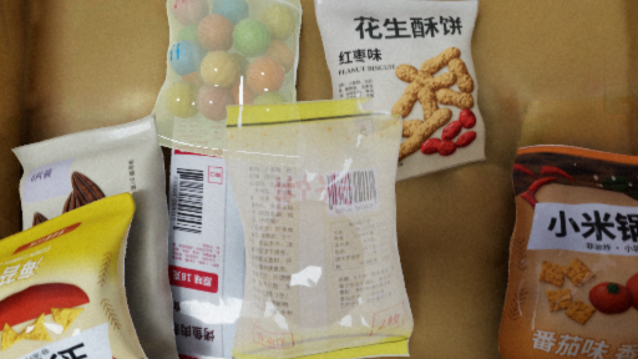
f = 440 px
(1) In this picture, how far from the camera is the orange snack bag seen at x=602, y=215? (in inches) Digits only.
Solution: 7.4
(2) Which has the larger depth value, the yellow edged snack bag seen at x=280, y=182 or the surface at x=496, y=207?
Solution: surface at x=496, y=207
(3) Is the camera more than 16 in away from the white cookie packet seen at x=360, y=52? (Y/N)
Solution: N
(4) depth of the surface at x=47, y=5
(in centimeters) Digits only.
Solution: 24.9
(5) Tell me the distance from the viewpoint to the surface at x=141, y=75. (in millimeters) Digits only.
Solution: 241
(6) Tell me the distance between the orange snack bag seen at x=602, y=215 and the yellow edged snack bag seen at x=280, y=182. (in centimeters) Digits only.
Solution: 14.0
